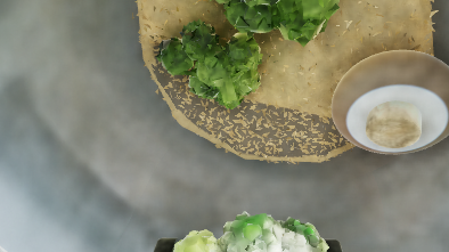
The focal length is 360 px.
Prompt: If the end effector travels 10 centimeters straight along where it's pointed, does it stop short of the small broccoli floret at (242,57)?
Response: No

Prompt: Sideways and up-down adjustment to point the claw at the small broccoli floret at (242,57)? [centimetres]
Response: Left 0.5 centimeters, up 5.7 centimeters

